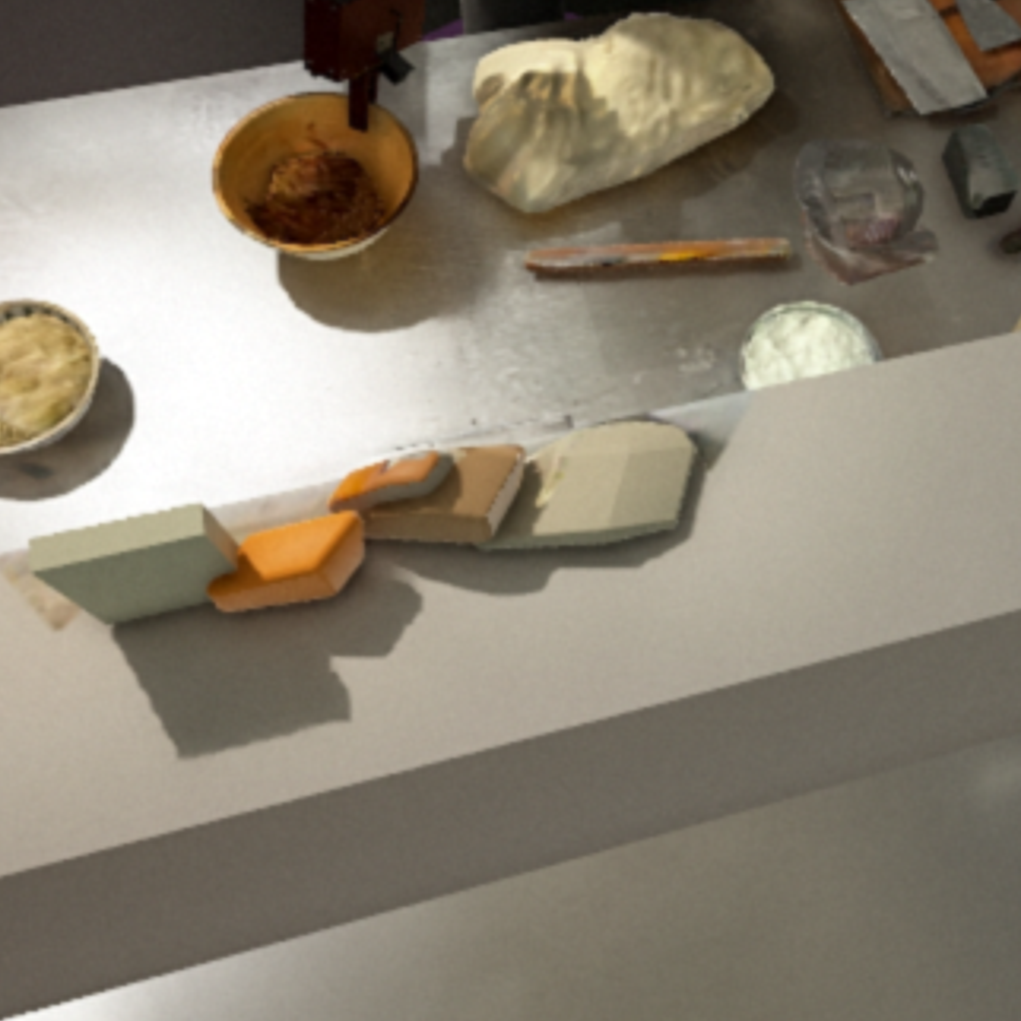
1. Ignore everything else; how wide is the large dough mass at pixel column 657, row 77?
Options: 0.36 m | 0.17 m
0.17 m
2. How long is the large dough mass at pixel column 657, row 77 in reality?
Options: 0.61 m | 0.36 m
0.36 m
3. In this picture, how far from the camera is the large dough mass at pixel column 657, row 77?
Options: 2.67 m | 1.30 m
1.30 m
